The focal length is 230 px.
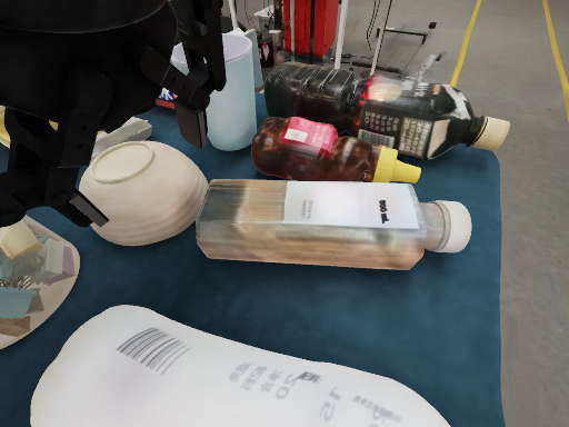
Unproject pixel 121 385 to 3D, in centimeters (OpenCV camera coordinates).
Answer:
(-7.2, 7.6, 10.2)

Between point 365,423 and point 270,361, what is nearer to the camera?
point 365,423

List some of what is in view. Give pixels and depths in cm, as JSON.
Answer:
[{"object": "dark red bottle", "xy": [353, 158], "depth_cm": 21.2}, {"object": "clear bottle", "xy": [343, 231], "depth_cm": 15.7}]

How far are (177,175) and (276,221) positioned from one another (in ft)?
0.37

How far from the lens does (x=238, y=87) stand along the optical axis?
0.23 m

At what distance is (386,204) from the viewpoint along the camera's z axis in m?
0.17

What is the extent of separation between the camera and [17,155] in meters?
0.10

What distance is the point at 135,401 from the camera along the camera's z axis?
0.325ft

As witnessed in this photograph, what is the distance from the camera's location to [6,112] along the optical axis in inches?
3.93

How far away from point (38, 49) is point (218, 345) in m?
0.14

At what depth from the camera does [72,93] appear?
8.8 cm

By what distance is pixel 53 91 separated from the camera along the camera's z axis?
0.09 meters

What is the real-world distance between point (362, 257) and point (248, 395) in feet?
0.35

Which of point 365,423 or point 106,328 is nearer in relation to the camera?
point 365,423

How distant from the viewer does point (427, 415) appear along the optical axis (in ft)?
0.32

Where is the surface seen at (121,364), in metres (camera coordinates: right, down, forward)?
(-0.076, 0.070, 0.107)

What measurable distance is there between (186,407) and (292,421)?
0.148ft
